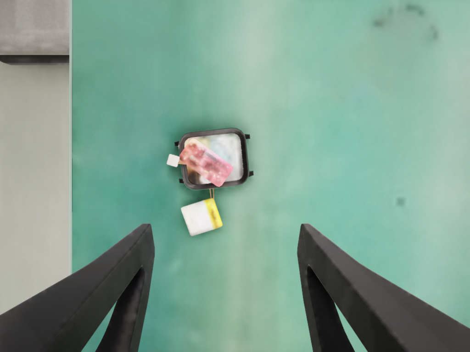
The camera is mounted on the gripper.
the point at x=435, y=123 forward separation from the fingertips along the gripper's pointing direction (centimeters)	11.1
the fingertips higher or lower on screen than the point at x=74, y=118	lower
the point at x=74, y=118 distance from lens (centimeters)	20.7
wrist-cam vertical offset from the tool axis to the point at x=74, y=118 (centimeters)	up: 0.3
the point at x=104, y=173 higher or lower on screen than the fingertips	higher
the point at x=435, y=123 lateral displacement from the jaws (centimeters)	right: 13.7
